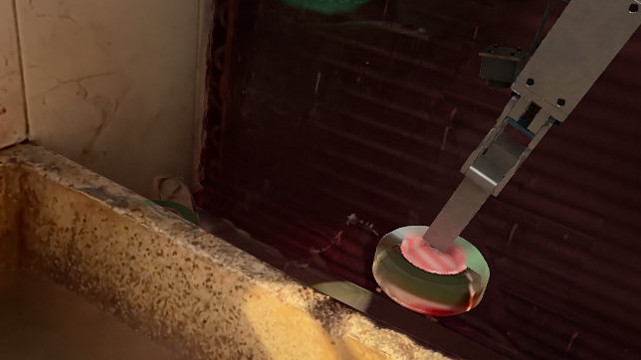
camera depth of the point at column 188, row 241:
53.3 cm
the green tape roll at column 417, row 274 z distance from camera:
48.8 cm
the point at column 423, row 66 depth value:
66.5 cm
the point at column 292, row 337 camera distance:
49.7 cm
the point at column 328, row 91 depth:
73.1 cm
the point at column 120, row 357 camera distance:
54.3 cm
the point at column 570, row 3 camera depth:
40.2 cm
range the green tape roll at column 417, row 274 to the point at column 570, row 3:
21.0 cm
